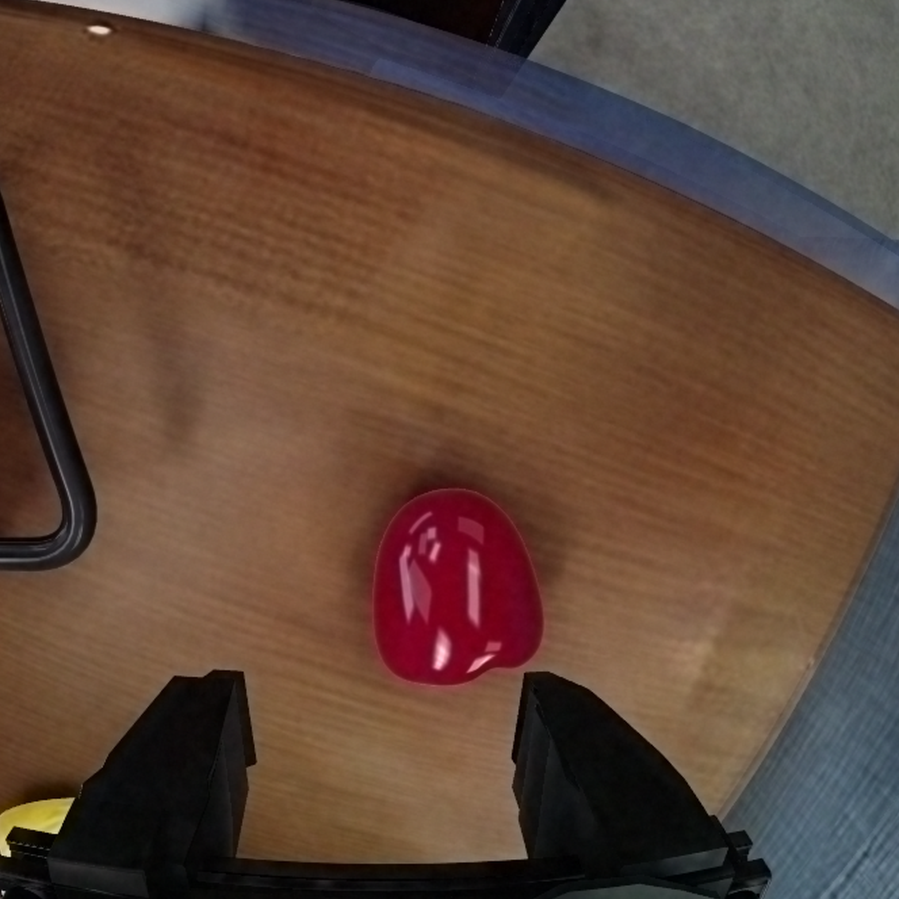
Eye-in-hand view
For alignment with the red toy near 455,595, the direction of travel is right.
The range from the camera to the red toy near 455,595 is 157 mm.
